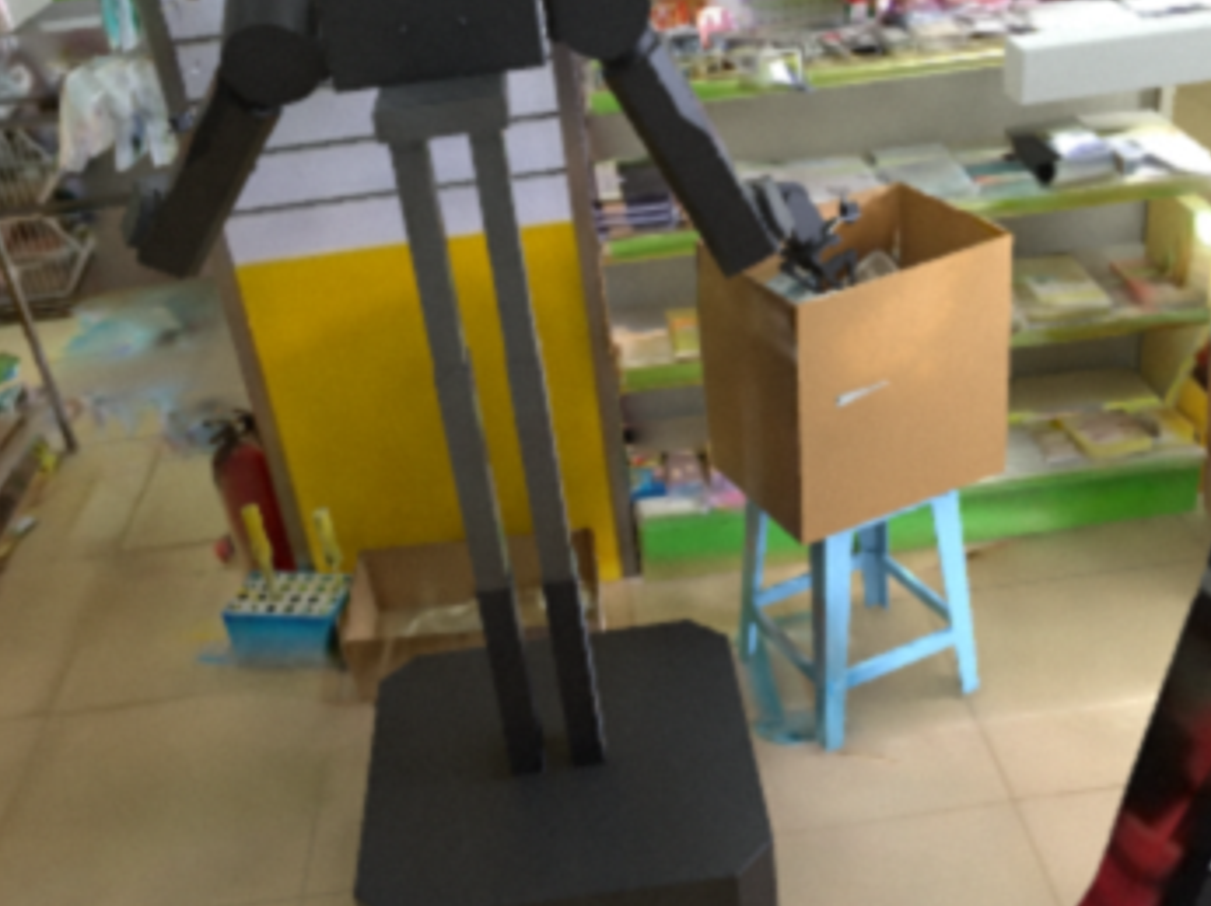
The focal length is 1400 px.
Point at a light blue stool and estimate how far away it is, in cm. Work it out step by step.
Position in the image: (873, 561)
Endpoints: (739, 626), (969, 618)
Span in pixels = √((969 − 739)² + (626 − 618)²) = 230 px
Physical span ≈ 43.3 cm
Distance from the camera = focal length × physical span ÷ span in pixels = 1400 × 43.3 ÷ 230 = 263.6 cm
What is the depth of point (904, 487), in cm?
227.5
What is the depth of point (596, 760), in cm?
215.9
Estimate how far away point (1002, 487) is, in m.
2.936
